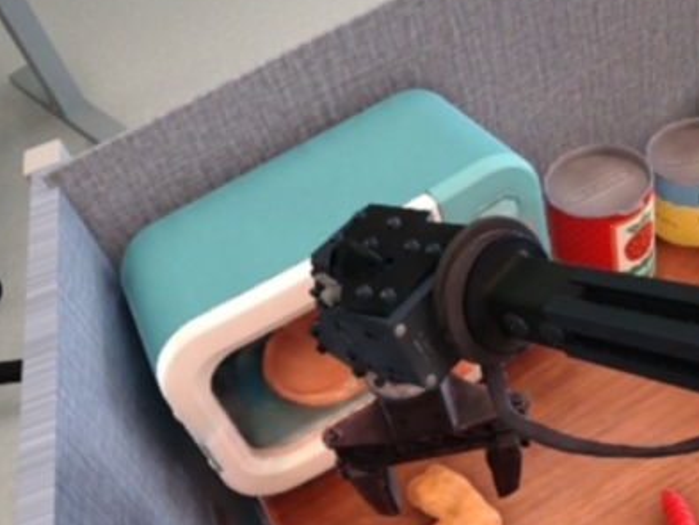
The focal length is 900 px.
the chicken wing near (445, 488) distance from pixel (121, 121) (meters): 1.910
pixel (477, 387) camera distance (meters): 0.429
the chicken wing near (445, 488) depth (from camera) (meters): 0.487
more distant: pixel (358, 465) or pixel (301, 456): pixel (301, 456)
